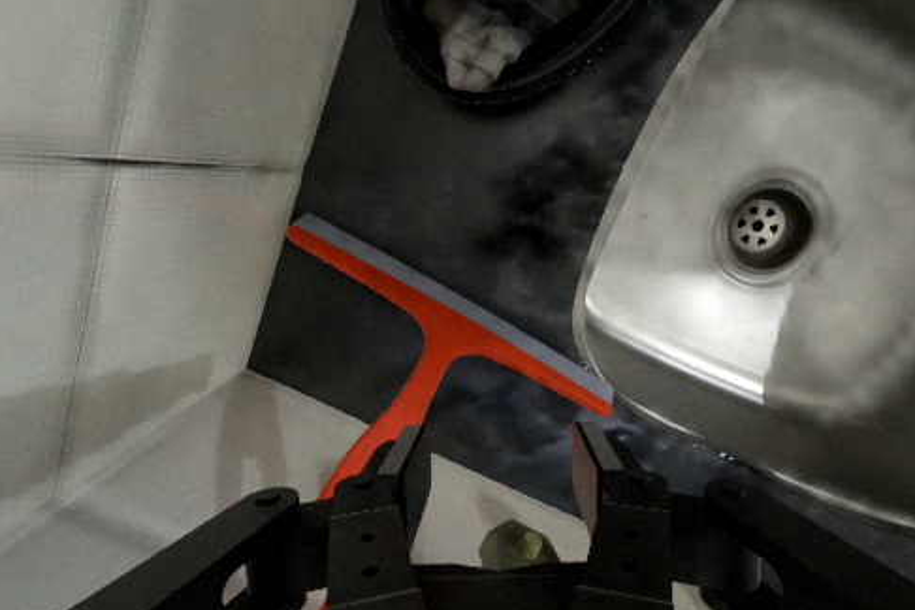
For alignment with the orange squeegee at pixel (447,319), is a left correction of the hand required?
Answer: yes
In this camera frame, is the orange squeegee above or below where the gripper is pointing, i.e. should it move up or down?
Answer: up
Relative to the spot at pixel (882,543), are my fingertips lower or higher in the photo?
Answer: higher
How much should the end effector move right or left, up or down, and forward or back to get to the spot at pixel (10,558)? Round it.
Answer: 19 cm left, then 6 cm down, then 3 cm forward
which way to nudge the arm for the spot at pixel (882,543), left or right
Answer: right
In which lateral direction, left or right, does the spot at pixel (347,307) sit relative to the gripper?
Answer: left
